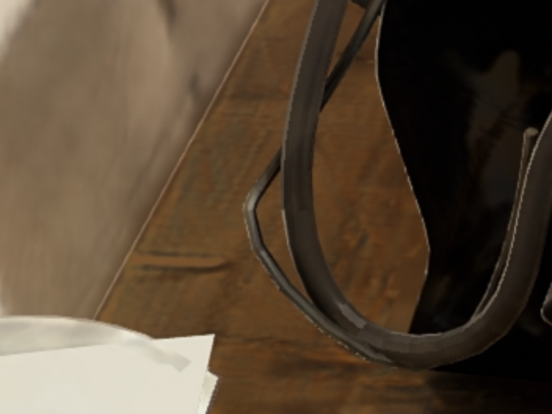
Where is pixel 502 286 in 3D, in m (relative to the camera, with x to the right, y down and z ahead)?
(0.069, 0.024, 0.889)

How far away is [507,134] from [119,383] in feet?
0.892

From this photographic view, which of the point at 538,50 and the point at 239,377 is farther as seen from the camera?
the point at 239,377

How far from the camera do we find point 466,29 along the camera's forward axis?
0.954m

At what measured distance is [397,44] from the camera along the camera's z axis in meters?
0.969

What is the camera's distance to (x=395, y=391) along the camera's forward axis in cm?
107.6

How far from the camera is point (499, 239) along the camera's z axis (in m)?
1.014

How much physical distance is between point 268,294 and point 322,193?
6.0 centimetres

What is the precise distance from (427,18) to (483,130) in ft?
0.160

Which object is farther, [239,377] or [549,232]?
[239,377]

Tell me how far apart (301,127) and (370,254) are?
0.768 ft

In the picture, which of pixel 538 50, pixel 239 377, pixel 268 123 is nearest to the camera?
pixel 538 50

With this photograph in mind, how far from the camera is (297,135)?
912 millimetres

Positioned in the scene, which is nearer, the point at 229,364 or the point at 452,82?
the point at 452,82

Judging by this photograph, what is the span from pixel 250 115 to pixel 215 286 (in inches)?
4.24

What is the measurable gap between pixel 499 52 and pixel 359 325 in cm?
10.5

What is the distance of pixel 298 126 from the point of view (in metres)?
0.911

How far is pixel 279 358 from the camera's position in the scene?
110.7 cm

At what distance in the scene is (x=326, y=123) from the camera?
47.75 inches

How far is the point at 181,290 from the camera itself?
1154 mm

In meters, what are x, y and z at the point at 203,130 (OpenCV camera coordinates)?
(-0.031, -0.032, 1.231)

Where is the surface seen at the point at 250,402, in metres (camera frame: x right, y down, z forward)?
(-0.010, 0.073, 1.092)

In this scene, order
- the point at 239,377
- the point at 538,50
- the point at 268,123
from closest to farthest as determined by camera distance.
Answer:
the point at 538,50 → the point at 239,377 → the point at 268,123
